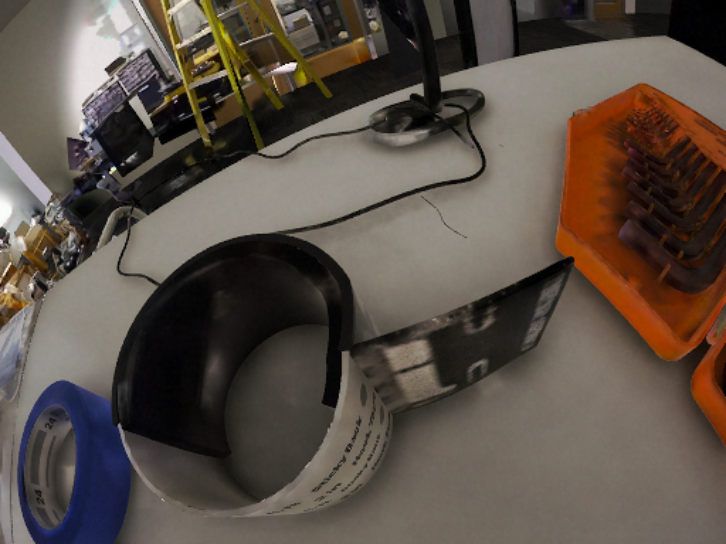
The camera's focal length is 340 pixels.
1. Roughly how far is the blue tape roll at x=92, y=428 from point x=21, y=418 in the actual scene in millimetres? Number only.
188
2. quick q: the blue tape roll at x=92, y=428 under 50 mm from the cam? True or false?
false
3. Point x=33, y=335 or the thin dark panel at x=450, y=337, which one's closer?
thin dark panel at x=450, y=337
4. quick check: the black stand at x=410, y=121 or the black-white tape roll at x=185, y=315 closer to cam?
black-white tape roll
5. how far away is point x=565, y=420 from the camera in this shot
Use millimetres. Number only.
97
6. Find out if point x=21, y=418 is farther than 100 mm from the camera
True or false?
true
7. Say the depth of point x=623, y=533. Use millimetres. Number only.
65
